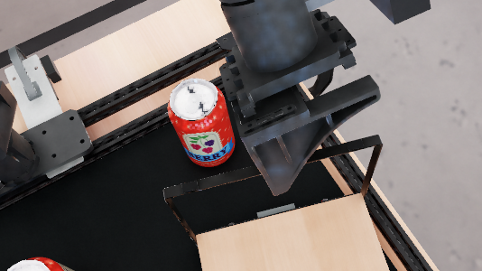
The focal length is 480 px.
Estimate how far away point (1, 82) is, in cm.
51.5
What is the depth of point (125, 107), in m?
0.68
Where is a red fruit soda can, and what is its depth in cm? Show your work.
Position in the image: (201, 108)
Edge pixels: (175, 129), (228, 115)
Apparent size = sqrt((228 - 175)**2 + (129 - 115)**2) = 55 px
Real size ~ 6.4 cm
Distance from the camera = focal length * real size / apparent size = 480 * 6.4 / 55 = 55.9 cm
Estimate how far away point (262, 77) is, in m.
0.35
